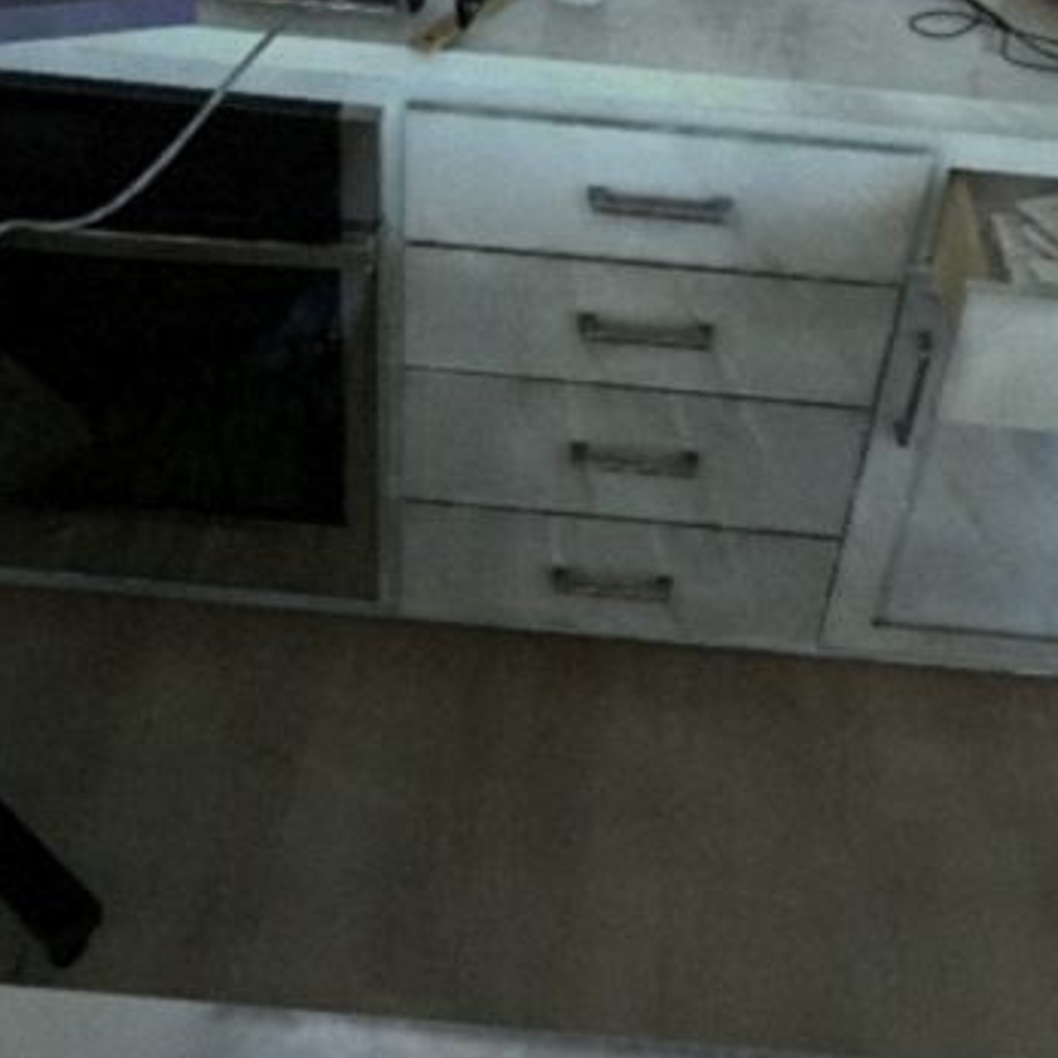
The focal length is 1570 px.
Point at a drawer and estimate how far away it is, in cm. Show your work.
Pixel: (614, 596)
Opposite edges: (402, 555), (825, 593)
Span in the image = √((825 - 402)² + (593 - 555)²) = 425 px
True span ≈ 52.8 cm
Distance from the camera = focal length · true span / span in the image = 1570 · 52.8 / 425 = 195.0 cm
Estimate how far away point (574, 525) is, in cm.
190.5
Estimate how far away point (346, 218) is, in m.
1.64
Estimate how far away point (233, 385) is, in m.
1.78
